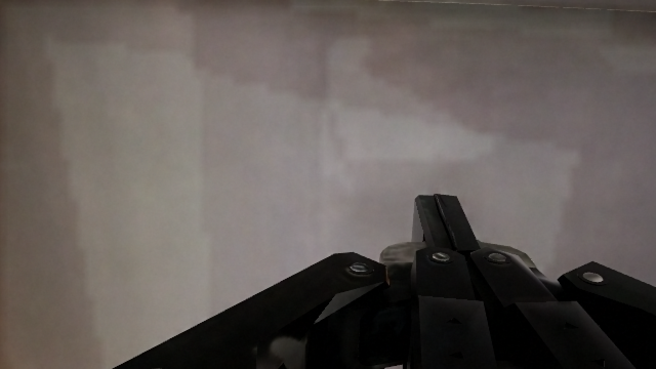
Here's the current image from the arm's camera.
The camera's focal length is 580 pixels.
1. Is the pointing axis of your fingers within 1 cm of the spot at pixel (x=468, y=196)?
nope
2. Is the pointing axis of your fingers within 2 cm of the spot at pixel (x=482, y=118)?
nope
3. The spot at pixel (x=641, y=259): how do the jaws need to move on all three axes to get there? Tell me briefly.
The fingertips need to go 8 cm right, 3 cm down and 3 cm forward.
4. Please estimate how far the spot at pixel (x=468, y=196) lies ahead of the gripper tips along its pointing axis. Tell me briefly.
6 cm forward.
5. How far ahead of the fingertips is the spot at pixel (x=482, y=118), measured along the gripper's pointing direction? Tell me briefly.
The spot at pixel (x=482, y=118) is 5 cm ahead.
